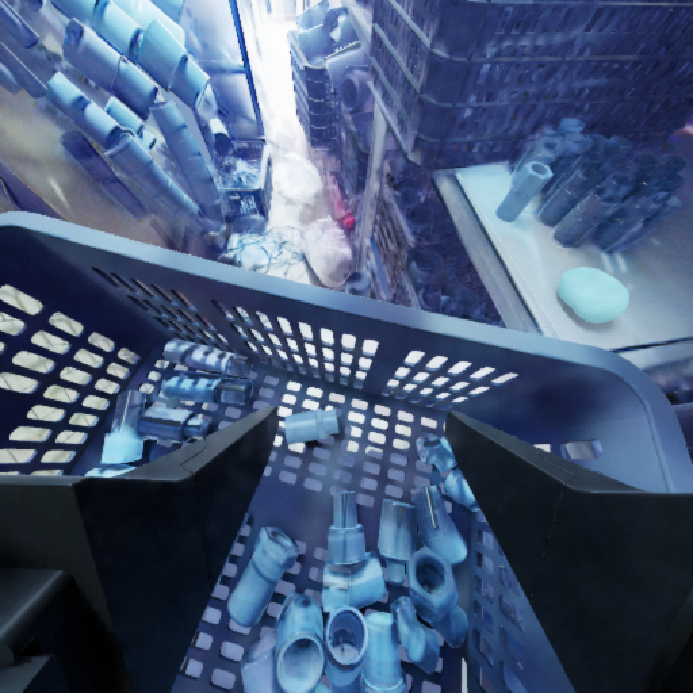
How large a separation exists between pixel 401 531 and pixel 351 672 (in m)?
0.090

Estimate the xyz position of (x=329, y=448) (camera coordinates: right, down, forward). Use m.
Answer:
(-0.019, 0.116, 0.274)

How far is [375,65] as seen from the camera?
1.347ft

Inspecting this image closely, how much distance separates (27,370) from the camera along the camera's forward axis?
202 mm

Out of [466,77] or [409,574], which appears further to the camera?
[466,77]

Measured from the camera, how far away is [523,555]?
0.215 ft

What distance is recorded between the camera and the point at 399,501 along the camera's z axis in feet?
0.838

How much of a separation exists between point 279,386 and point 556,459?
0.902 ft

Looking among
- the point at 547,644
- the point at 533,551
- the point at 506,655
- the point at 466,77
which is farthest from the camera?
the point at 466,77

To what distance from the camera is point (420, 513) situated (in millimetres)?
230

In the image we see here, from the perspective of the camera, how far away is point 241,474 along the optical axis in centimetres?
7.4

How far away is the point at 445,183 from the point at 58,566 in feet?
1.484

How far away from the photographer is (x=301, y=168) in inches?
52.44

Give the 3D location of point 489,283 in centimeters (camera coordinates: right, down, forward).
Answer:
(17.5, -7.7, 29.5)

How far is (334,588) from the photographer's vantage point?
198 mm

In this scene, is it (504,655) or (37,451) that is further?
(37,451)

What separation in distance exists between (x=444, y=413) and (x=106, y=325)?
389 mm
